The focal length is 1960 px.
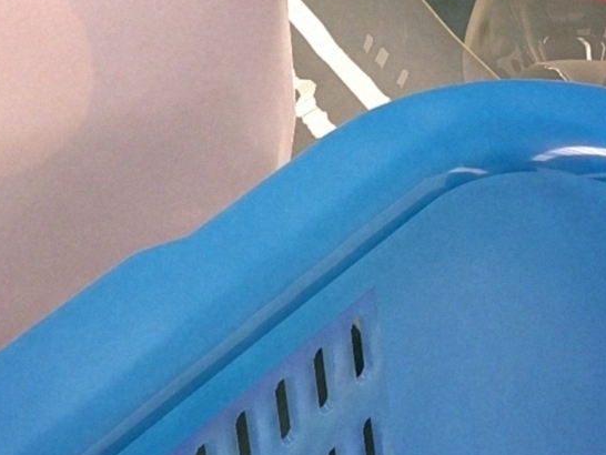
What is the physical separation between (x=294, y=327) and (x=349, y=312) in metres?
0.01

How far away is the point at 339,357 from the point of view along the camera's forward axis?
0.819ft

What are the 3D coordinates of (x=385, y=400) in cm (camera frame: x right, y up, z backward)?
(1.1, -2.3, -26.1)

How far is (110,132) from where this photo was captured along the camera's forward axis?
0.31 metres

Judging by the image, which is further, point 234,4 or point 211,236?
point 234,4

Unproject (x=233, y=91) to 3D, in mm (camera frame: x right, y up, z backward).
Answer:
(-11, 22, -322)

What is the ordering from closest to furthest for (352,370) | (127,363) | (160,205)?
(127,363) → (352,370) → (160,205)

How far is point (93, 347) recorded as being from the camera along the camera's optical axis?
228mm

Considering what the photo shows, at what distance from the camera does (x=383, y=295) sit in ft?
0.83

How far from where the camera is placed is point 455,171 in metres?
0.26

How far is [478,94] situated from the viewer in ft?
0.88

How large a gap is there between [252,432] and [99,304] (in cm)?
2.5

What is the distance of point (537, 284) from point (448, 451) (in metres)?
0.03

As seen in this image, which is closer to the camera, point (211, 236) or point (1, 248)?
point (211, 236)

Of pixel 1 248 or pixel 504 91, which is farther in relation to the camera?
pixel 1 248

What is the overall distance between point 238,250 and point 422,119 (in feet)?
0.12

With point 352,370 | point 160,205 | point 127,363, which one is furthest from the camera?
point 160,205

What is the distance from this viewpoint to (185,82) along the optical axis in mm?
315

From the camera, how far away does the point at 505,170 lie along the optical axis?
26.1cm

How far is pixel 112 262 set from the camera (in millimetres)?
337

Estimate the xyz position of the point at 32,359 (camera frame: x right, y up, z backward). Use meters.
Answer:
(-0.031, -0.015, -0.226)

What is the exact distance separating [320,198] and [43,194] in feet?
0.27

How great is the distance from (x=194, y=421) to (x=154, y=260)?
0.02 metres
